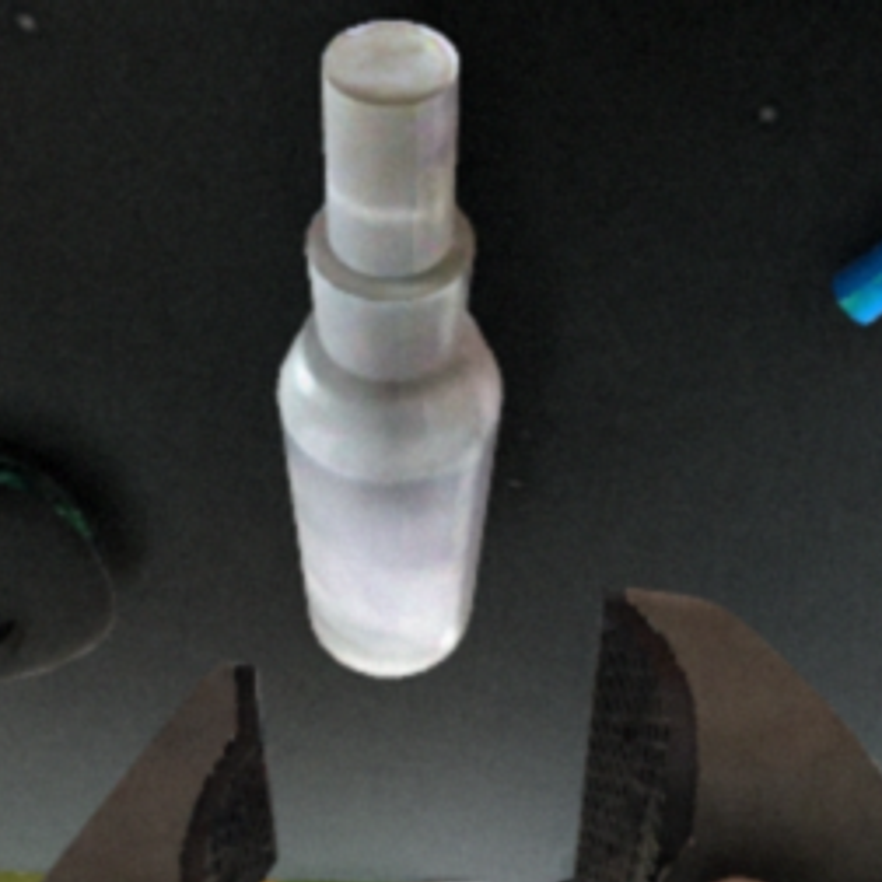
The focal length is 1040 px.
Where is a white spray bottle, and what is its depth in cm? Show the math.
Pixel: (393, 421)
Endpoints: (290, 348), (490, 348)
Span in the image = 490 - 290 = 200 px
True span ≈ 2.6 cm
Depth = focal length · true span / span in the image = 1040 · 2.6 / 200 = 13.5 cm
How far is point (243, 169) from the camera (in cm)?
13.0
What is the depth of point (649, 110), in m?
0.121
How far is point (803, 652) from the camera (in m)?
0.246
